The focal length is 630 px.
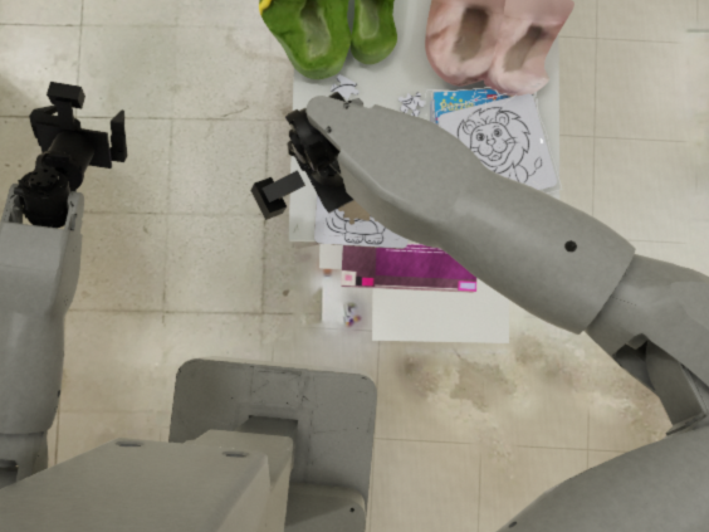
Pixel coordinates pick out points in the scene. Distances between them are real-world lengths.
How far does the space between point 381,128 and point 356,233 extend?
28.7 centimetres

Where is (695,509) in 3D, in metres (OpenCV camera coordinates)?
(0.244, 0.175, 0.443)

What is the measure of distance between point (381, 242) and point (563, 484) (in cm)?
45.3

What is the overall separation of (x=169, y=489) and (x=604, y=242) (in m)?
0.430

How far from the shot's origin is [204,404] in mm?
1533

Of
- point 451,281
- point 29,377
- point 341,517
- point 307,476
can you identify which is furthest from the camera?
point 307,476

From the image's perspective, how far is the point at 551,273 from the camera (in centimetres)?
54.1

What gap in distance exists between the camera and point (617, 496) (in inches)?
17.72

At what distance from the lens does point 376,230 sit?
34.22 inches

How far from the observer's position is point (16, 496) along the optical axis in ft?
1.557

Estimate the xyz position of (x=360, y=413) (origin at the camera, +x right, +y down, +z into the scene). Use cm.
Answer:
(1.4, 36.1, 153.0)

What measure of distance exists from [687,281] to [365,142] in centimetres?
30.4

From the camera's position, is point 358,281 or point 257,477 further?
point 358,281

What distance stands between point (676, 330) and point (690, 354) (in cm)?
2.2

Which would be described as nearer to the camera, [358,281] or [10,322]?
[10,322]

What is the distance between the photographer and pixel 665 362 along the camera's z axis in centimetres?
53.7

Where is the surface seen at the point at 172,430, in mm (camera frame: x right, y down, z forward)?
(-445, 403, 1526)

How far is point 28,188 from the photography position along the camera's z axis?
0.842 m

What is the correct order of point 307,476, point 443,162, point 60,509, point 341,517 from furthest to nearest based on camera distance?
1. point 307,476
2. point 341,517
3. point 443,162
4. point 60,509

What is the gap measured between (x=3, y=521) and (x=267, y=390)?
1.127 m

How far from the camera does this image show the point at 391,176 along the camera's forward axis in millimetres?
580

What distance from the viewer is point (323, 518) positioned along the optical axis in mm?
1348

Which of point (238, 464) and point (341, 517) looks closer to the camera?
point (238, 464)
